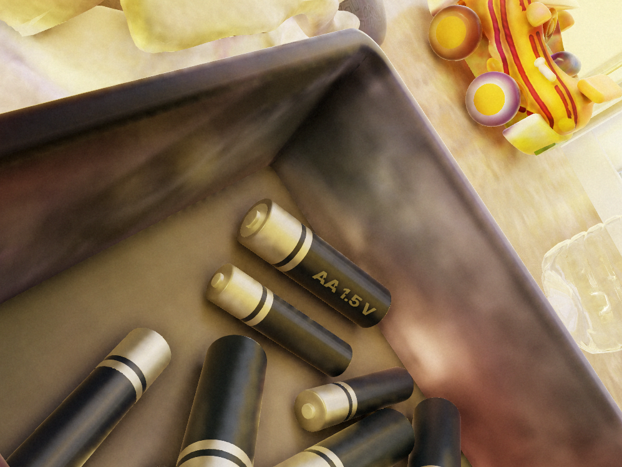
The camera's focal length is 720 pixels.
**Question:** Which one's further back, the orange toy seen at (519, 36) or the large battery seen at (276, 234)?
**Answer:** the orange toy

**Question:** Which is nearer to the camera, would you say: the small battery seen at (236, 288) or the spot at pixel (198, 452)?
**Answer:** the spot at pixel (198, 452)

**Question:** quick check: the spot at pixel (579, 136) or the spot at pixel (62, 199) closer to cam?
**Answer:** the spot at pixel (62, 199)

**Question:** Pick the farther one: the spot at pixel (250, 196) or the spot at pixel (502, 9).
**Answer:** the spot at pixel (502, 9)

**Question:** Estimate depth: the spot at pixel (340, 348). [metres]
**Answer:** roughly 0.190 m

